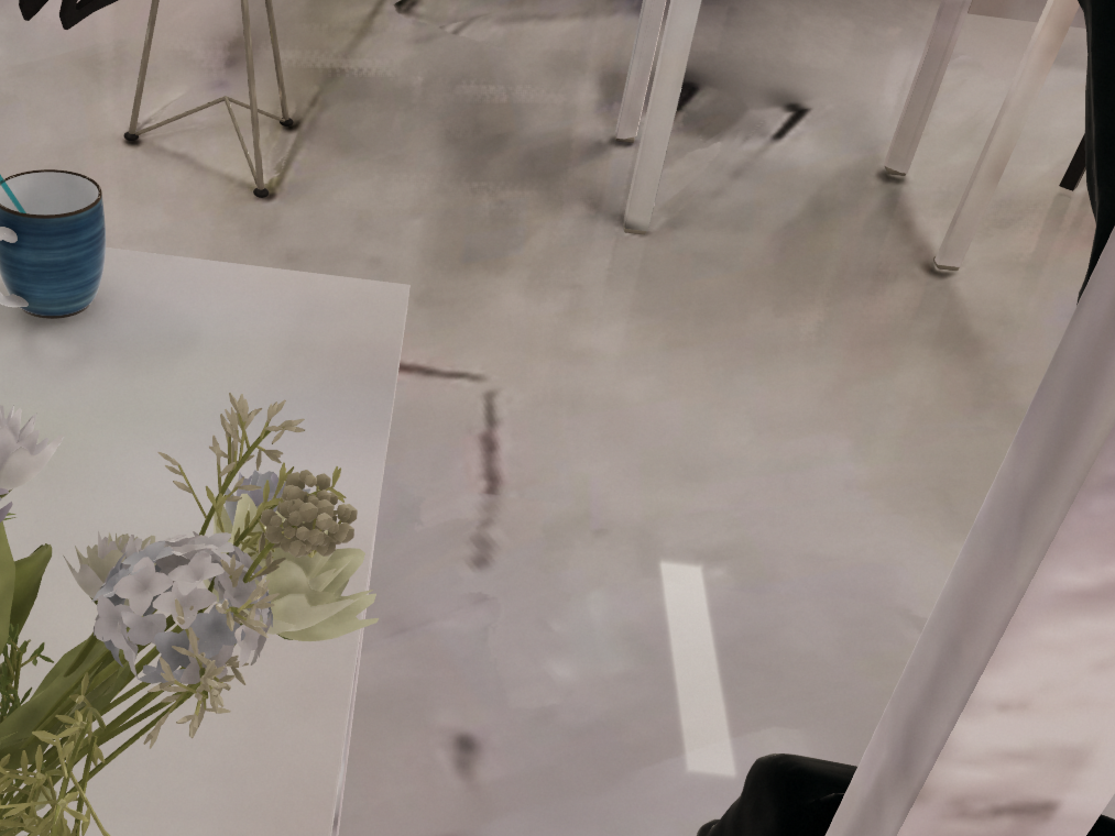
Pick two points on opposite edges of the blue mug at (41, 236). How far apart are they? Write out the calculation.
True size ≈ 11.3 cm
Endpoints: (29, 314), (53, 169)
Size in pixels = √((53 - 29)² + (314 - 169)²) = 147 px
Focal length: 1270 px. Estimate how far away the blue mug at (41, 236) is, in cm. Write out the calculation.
Distance = focal length · true size / size in pixels = 1270 · 11.3 / 147 = 97.6 cm
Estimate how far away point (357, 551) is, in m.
0.407
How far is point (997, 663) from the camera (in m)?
0.277
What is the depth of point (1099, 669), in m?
0.276
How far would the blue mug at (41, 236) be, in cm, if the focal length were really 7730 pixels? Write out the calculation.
Distance = focal length · true size / size in pixels = 7730 · 11.3 / 147 = 594.2 cm
